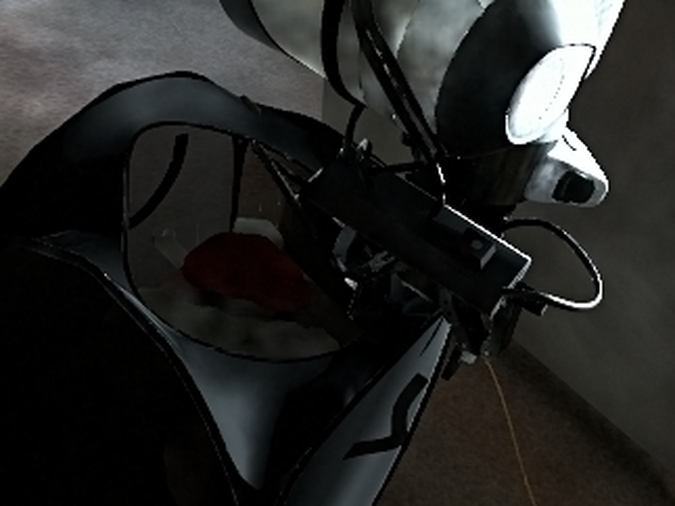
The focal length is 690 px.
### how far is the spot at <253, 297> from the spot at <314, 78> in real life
141.8 cm

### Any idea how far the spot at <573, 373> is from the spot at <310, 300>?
59.1 cm

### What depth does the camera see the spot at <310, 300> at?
75.1 cm

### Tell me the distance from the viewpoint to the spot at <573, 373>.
112.2 cm

